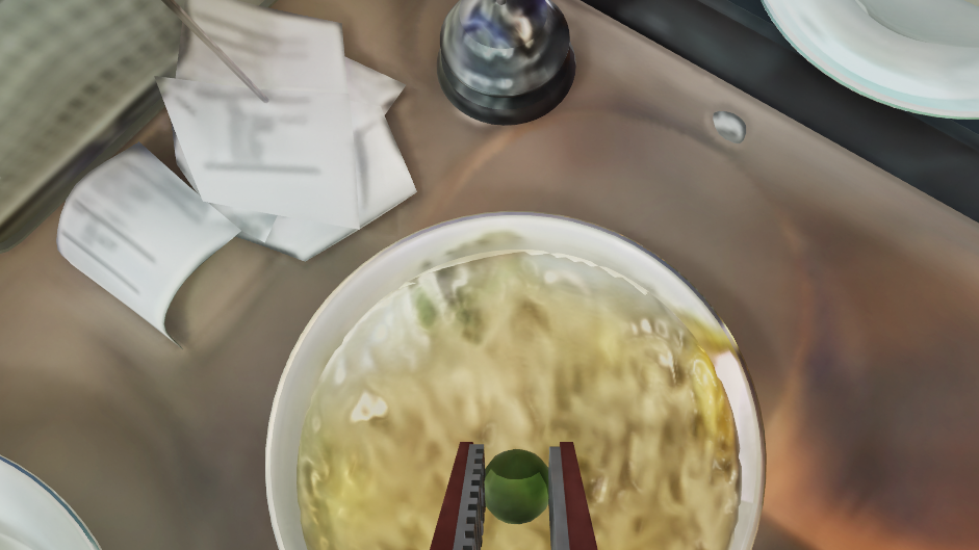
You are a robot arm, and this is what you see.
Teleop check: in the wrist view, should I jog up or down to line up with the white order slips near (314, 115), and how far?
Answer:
up: 3.3 in
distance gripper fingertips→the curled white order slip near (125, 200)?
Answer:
10.3 in
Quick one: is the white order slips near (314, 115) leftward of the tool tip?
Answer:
yes
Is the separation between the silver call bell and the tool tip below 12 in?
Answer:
yes
